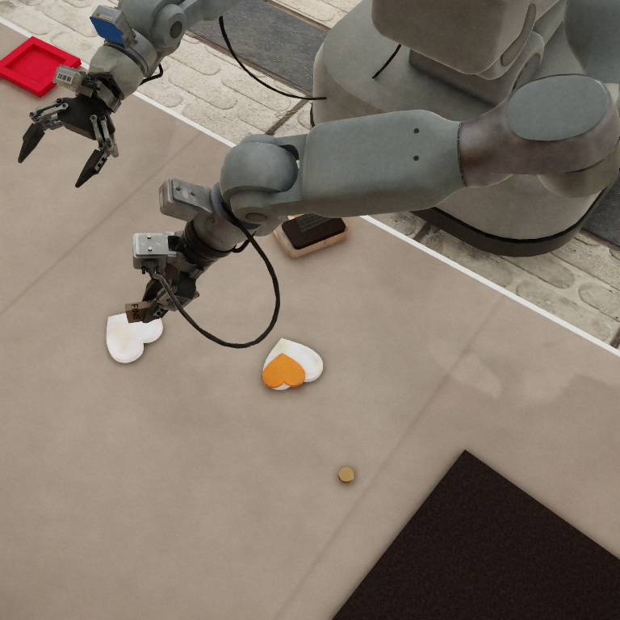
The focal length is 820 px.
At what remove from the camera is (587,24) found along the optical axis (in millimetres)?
848

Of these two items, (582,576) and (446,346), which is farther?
(446,346)

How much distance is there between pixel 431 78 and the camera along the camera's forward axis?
1.428 m

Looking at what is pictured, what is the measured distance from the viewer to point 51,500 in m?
1.064

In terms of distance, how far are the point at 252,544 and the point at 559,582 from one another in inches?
15.05

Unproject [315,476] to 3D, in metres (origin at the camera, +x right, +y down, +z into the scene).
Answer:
(0.007, 0.222, 1.084)

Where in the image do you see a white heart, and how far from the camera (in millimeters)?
[284, 345], 1185 millimeters

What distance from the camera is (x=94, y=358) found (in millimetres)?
1181

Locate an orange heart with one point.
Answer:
(291, 375)

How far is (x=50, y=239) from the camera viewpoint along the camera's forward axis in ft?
4.270

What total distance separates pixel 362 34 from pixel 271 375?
711mm

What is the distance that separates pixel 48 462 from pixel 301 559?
36.3 centimetres

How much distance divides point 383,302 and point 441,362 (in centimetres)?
13.2

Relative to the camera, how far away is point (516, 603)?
0.988m

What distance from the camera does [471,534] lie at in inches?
40.71

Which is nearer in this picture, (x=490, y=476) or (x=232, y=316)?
(x=490, y=476)

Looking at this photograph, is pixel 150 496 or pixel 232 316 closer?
pixel 150 496

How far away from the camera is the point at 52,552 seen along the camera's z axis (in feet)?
3.366

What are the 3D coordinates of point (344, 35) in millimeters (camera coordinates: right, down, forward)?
(63, -507, 1505)
